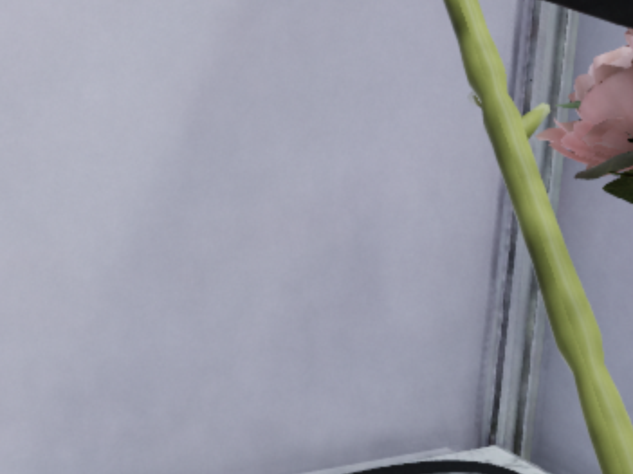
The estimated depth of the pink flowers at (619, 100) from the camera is 59 centimetres.
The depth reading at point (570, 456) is 114 centimetres.
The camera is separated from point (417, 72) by 107 centimetres.
